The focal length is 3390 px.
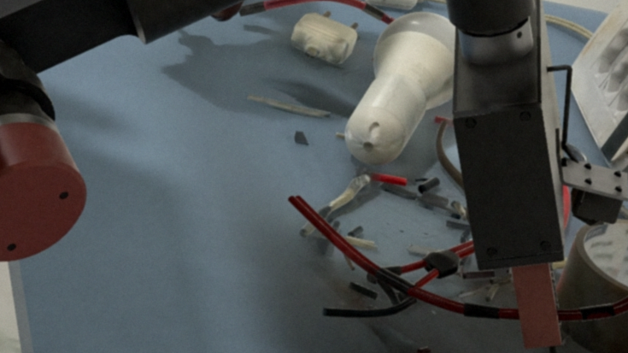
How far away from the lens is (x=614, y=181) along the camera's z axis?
173.8cm

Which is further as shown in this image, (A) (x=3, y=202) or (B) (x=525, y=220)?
(B) (x=525, y=220)

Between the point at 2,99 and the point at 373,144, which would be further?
the point at 373,144

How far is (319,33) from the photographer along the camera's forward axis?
208.2 centimetres

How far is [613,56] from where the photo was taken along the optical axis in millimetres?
2128

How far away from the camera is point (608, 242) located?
1914mm

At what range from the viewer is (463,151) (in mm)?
1654

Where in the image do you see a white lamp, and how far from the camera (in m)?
(390, 107), 1.976 m

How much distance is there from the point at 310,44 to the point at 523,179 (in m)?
0.435

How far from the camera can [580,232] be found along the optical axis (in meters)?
1.887

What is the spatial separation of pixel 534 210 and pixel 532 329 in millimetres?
119

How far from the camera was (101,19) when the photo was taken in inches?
62.45

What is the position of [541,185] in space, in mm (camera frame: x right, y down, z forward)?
(111, 4, 1661)

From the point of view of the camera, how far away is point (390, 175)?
1972 millimetres

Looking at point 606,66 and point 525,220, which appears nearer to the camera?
point 525,220

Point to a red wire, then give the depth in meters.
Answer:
[467, 308], 1.778 meters

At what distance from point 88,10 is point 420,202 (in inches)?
16.66

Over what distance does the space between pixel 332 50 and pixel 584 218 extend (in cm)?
37.6

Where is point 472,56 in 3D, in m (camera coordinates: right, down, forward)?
(0.079, -0.060, 1.693)
